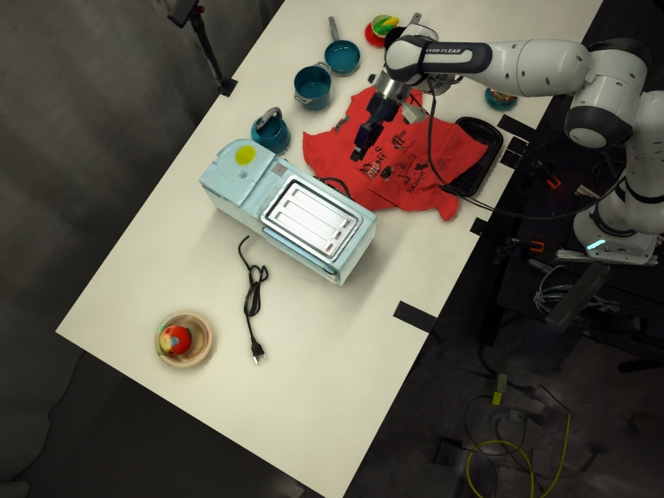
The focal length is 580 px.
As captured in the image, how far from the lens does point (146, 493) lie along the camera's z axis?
2241 millimetres

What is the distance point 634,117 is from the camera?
1072mm

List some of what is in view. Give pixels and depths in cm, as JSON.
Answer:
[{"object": "grey metal tray", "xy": [299, 200], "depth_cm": 150.4}, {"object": "teal pot", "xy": [317, 95], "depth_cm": 181.1}, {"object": "light blue toaster oven", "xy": [227, 185], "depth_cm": 150.7}, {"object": "teal frying pan", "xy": [340, 62], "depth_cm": 184.2}, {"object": "red yellow toy fruit", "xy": [170, 342], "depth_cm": 153.3}]

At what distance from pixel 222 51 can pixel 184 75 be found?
0.536ft

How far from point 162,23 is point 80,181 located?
1.818ft

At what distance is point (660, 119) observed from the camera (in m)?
1.062

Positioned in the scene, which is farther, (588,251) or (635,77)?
(588,251)

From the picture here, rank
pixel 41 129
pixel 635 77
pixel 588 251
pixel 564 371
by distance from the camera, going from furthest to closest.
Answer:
pixel 564 371 → pixel 588 251 → pixel 41 129 → pixel 635 77

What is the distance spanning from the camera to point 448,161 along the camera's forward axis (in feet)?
5.595

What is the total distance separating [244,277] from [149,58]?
0.674 m

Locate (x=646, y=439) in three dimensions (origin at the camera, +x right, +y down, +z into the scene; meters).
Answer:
(1.219, 0.738, 2.233)

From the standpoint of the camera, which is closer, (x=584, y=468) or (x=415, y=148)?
(x=415, y=148)

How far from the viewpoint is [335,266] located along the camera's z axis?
4.726 ft

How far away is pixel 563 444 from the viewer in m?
2.238

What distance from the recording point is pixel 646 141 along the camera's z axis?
1.101 metres

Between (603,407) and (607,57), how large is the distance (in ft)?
5.399

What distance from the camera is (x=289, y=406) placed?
155.0 centimetres

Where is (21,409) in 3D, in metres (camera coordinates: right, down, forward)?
(-1.144, 0.591, 2.122)
